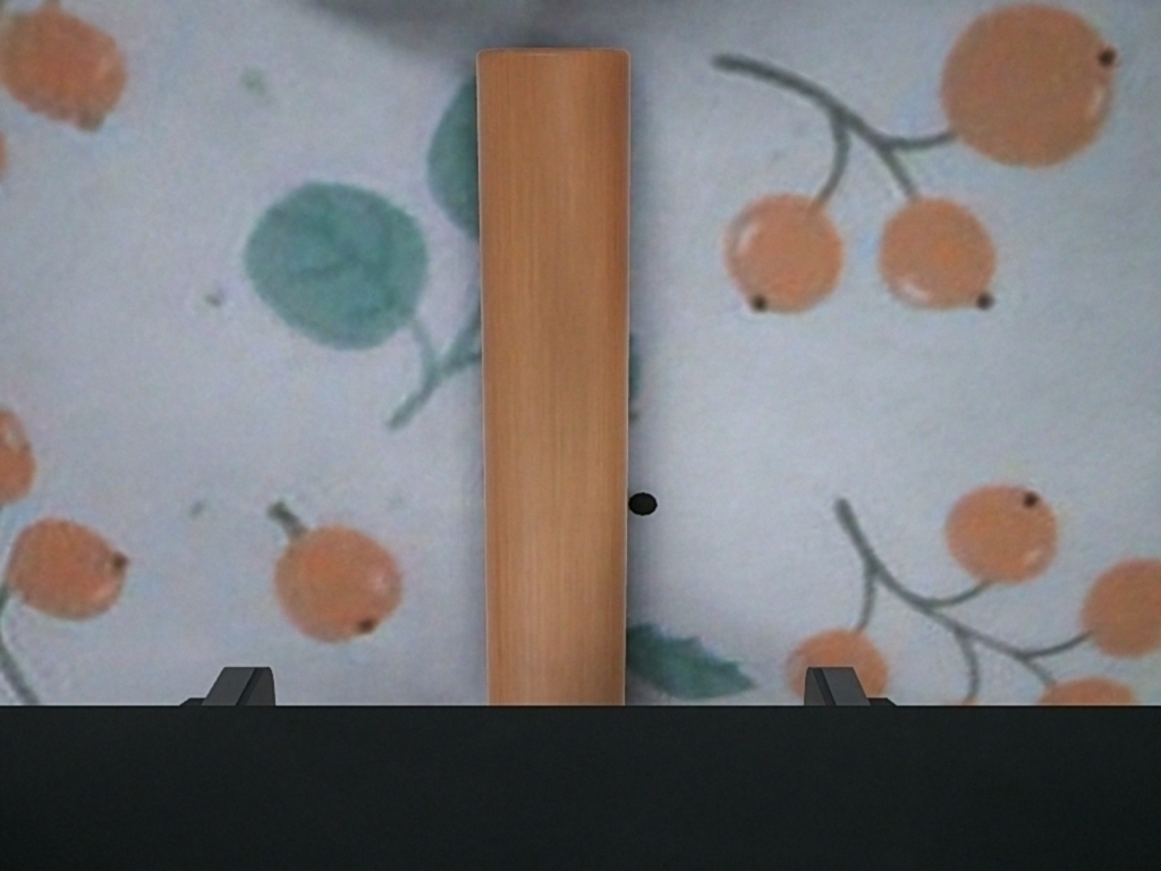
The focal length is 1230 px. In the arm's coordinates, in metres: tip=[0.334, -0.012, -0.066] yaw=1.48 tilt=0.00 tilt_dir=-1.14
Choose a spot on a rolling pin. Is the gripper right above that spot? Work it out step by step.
Rolling pin: pixel (544, 205)
Spot straight below the gripper: (544, 659)
Error right in the picture ≈ 0.001 m
Error up in the picture ≈ 0.080 m
Picture right, in the arm's axes = (cos(yaw), sin(yaw)) = (cos(1.48), sin(1.48)) = (0.091, 0.996)
Picture up, in the arm's axes = (-sin(yaw), cos(yaw)) = (-0.996, 0.091)
Move = error right * picture right + error up * picture up = 0.001 * (0.091, 0.996) + 0.080 * (-0.996, 0.091) = (-0.080, 0.008) m
Goal = tip + move = (0.334, -0.012) + (-0.080, 0.008) = (0.254, -0.004) m
Distance to move = sqrt((-0.080)^2 + 0.008^2) = 0.080 m
Lined up (within 0.02 m)? 0.080 >= 0.02, so no
